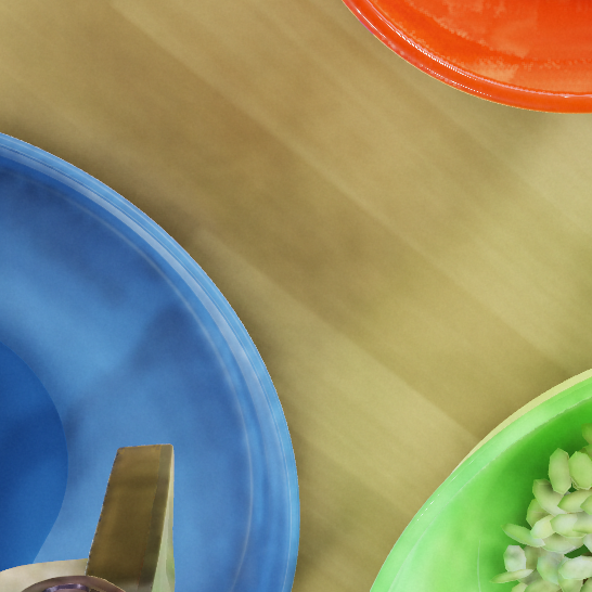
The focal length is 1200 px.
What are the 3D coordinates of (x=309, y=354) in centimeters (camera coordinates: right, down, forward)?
(0.3, 1.4, 28.3)

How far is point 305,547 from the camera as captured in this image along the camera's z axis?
29.9 centimetres

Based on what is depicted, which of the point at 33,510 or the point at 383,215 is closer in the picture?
the point at 33,510

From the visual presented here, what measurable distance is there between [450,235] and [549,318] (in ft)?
0.102

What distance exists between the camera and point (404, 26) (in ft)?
0.697

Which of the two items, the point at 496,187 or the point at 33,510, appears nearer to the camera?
the point at 33,510

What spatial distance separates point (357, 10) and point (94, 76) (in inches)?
3.07

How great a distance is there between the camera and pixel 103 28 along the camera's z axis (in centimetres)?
26.1

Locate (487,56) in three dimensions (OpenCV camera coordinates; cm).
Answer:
(3.5, -4.4, 22.4)

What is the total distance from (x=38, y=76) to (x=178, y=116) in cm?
3.1

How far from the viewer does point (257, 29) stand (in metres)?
0.261

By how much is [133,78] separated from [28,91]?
2.3cm

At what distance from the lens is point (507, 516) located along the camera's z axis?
0.294 meters

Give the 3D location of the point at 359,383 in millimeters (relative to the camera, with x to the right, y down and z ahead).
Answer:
(15, 21, 286)

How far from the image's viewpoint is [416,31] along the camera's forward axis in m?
0.215

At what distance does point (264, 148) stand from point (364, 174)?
0.023m

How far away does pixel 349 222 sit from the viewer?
27.4 centimetres

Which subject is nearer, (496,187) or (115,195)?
(115,195)

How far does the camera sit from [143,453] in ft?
0.497

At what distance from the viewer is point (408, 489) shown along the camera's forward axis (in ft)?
0.965

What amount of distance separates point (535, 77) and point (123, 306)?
109mm
